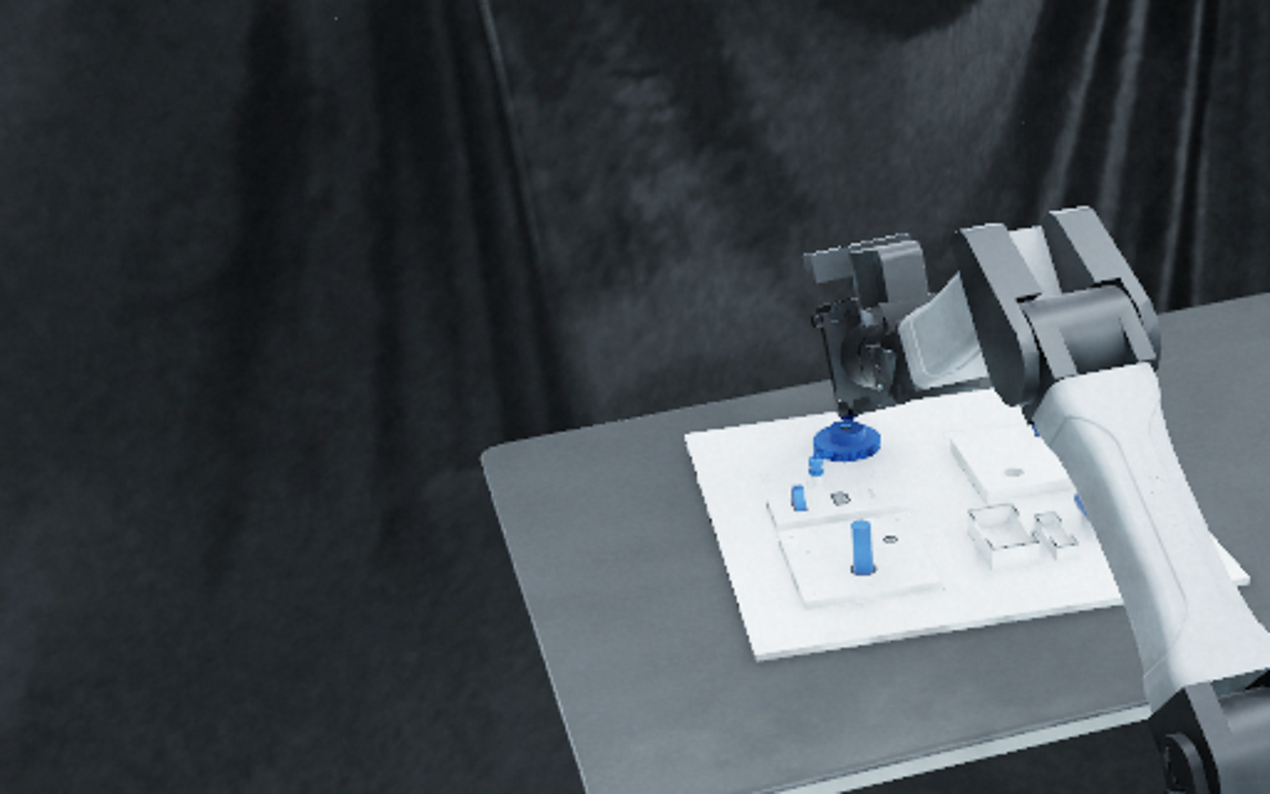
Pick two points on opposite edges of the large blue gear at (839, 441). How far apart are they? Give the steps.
Actual span ≈ 6.1 cm
Edges: (813, 441), (880, 441)
Span in pixels = 880 − 813 = 67 px
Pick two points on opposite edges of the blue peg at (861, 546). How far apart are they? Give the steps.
Actual span ≈ 4.6 cm
Edges: (861, 519), (861, 575)
Span in pixels = 575 − 519 = 56 px
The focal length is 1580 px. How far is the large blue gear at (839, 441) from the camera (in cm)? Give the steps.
Distance = focal length × actual span ÷ span in pixels = 1580 × 6.1 ÷ 67 = 143.9 cm
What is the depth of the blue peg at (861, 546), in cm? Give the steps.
Distance = focal length × actual span ÷ span in pixels = 1580 × 4.6 ÷ 56 = 129.8 cm
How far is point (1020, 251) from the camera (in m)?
1.033
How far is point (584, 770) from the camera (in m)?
1.095
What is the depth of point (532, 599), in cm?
130.4
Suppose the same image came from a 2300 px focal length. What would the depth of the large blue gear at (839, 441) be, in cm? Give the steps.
Distance = focal length × actual span ÷ span in pixels = 2300 × 6.1 ÷ 67 = 209.4 cm
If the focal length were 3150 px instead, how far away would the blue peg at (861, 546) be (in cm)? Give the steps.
Distance = focal length × actual span ÷ span in pixels = 3150 × 4.6 ÷ 56 = 258.7 cm
